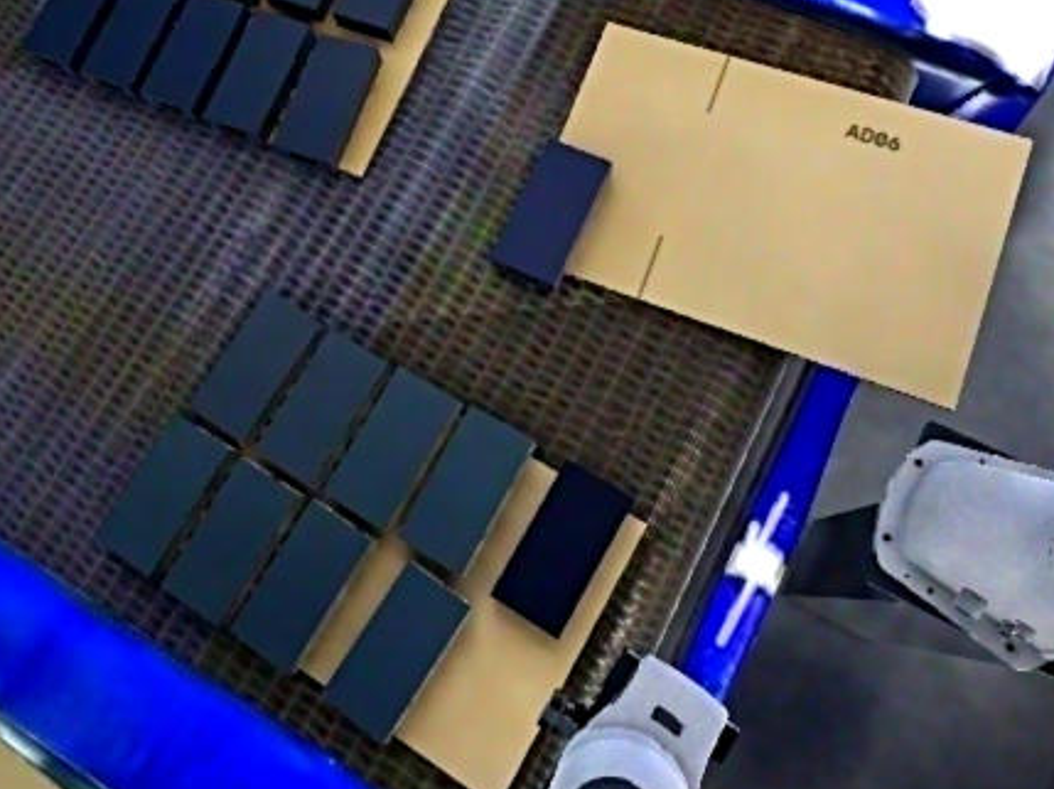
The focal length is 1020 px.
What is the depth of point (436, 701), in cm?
100.8
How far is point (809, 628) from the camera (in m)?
1.71
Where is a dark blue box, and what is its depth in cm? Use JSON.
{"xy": [303, 446], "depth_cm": 107.7}
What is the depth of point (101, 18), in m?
1.31
